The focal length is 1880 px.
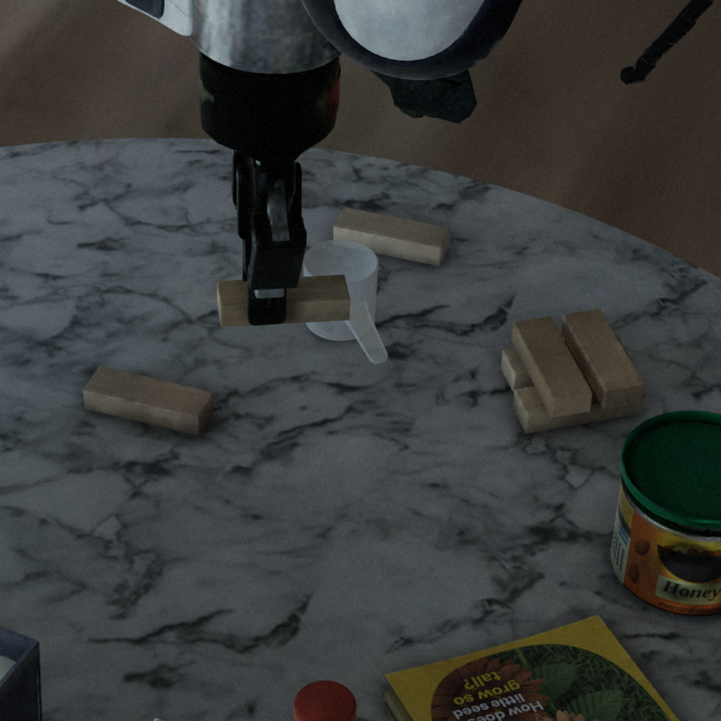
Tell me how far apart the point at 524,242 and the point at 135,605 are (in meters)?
0.410

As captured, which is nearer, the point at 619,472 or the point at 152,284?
the point at 619,472

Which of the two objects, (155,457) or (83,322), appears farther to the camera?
(83,322)

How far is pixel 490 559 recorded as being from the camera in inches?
41.32

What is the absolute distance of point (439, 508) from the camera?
1.080 meters

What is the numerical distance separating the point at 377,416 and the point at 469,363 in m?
0.078

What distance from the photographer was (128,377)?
113.9 cm

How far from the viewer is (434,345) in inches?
46.98

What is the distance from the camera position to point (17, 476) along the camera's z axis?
1093mm

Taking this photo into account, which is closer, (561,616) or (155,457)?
(561,616)

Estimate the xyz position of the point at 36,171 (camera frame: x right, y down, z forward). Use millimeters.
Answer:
(-229, -134, 1334)

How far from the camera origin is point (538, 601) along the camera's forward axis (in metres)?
1.026

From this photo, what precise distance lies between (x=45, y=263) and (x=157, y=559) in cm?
28.7

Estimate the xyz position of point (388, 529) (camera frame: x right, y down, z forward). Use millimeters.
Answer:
(16, 96, 1066)

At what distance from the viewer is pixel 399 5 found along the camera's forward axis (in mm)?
805

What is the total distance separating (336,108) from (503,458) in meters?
0.244

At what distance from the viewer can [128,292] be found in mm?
1229

